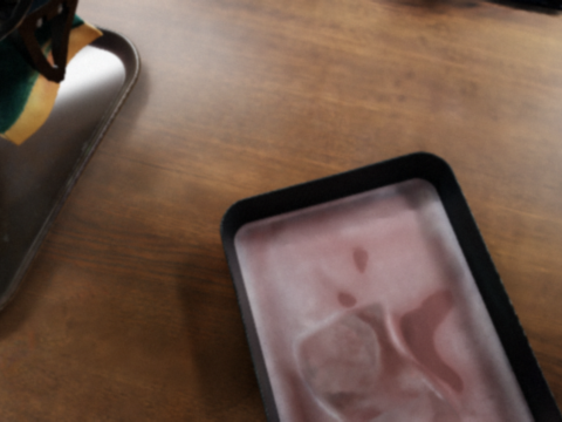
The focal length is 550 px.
Input: So which is further, the point at (334, 306) or the point at (342, 72)?
Output: The point at (342, 72).
Input: Where along the depth axis is the point at (477, 337), counting from the camera in cm?
Output: 40.1 centimetres.
Input: Between the point at (299, 95) and the point at (477, 337), how far is it in cm?
Output: 25.8 centimetres.
Input: How far off is the point at (473, 167) from whoever took this picture in cm?
Output: 46.8 centimetres.
Input: How long would a straight line from the point at (334, 306) to the point at (398, 183) be in cm?
Output: 11.6 centimetres.
Input: The point at (473, 167) is how far from the point at (342, 72) in cm?
Output: 14.9 centimetres.
Input: What's the distance to the point at (299, 95) from the camera position in cm?
Output: 50.4 centimetres.
